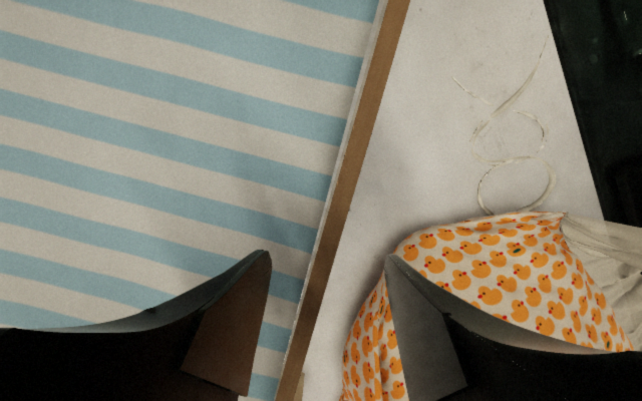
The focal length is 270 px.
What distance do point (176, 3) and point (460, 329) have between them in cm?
23.3

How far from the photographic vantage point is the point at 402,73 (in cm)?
27.1

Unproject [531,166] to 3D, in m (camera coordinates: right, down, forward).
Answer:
(0.221, -0.035, 0.281)

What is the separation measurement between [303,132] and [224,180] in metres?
0.069

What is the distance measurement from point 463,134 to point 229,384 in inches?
11.45

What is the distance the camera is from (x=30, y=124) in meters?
0.199

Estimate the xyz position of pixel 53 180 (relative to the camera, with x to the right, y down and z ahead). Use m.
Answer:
(-0.203, -0.015, 0.202)

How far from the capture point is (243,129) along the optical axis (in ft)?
0.627

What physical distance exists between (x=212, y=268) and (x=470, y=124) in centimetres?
28.2

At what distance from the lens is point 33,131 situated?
0.200 m

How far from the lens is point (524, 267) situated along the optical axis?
243 mm

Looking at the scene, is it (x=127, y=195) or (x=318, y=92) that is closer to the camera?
(x=318, y=92)

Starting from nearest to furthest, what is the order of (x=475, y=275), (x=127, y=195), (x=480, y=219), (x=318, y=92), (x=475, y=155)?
1. (x=318, y=92)
2. (x=127, y=195)
3. (x=475, y=275)
4. (x=480, y=219)
5. (x=475, y=155)

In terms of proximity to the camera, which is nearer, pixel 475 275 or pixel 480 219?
pixel 475 275

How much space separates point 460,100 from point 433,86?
0.104 feet

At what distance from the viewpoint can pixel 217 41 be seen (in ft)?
0.588

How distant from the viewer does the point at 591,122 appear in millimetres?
269

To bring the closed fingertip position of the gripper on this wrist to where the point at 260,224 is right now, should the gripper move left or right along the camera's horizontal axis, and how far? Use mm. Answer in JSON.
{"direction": "left", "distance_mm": 49}

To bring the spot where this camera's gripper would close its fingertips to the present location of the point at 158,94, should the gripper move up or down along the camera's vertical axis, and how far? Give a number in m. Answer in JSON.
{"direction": "up", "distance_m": 0.101}

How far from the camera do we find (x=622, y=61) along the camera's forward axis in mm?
261

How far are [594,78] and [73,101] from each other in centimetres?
45.9

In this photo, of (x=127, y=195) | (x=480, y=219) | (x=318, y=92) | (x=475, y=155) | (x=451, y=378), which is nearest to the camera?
(x=451, y=378)

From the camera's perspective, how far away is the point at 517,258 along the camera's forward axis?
244 mm

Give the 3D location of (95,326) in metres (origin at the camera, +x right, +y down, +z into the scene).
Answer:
(-0.050, 0.028, 0.060)

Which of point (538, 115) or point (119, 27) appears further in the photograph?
point (538, 115)

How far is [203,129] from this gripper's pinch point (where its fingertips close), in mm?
128

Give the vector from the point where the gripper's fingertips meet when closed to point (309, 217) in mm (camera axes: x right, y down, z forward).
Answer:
(-12, -14, 53)
